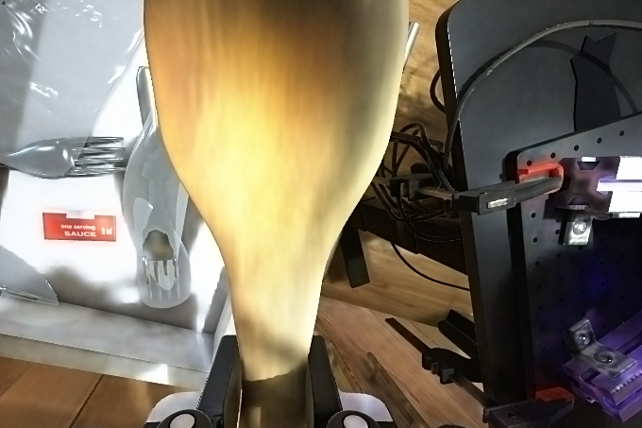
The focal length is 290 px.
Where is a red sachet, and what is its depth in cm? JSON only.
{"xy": [81, 226], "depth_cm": 23.0}
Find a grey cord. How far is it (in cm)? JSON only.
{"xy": [550, 30], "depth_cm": 23.6}
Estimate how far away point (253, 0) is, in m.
0.08
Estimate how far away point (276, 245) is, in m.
0.09
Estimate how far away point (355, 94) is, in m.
0.08
